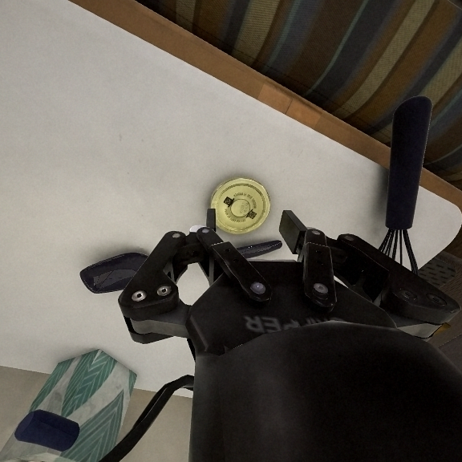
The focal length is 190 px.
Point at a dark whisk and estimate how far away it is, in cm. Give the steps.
Position in the image: (407, 188)
Opposite edges: (399, 249), (411, 97)
Size in the image = √((411 − 399)² + (249 − 97)²) = 152 px
Actual size ≈ 14.5 cm
Distance = focal length × actual size ÷ size in the image = 190 × 14.5 ÷ 152 = 18.1 cm
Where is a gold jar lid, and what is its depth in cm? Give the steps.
Position in the image: (238, 200)
Opposite edges: (230, 177), (251, 231)
Size in the image = √((251 − 230)² + (231 − 177)²) = 58 px
Actual size ≈ 6.6 cm
Distance = focal length × actual size ÷ size in the image = 190 × 6.6 ÷ 58 = 21.6 cm
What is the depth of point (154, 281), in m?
0.084
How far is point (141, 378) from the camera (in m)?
0.410
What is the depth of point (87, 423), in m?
0.288
